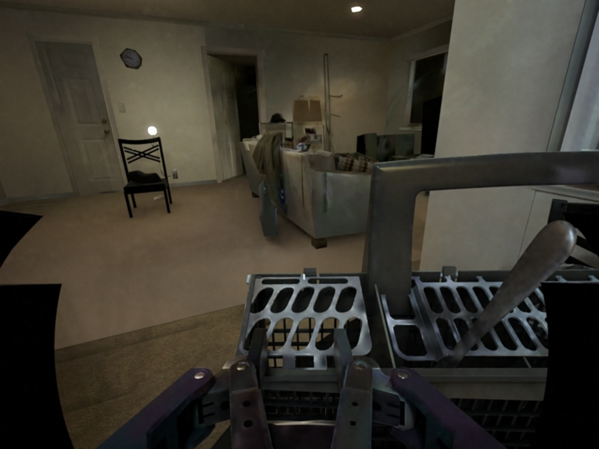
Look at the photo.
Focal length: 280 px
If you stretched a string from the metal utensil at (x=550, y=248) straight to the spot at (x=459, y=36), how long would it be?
110.8 centimetres
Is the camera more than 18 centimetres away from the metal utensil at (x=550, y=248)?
no
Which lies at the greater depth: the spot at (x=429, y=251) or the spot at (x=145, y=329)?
the spot at (x=145, y=329)
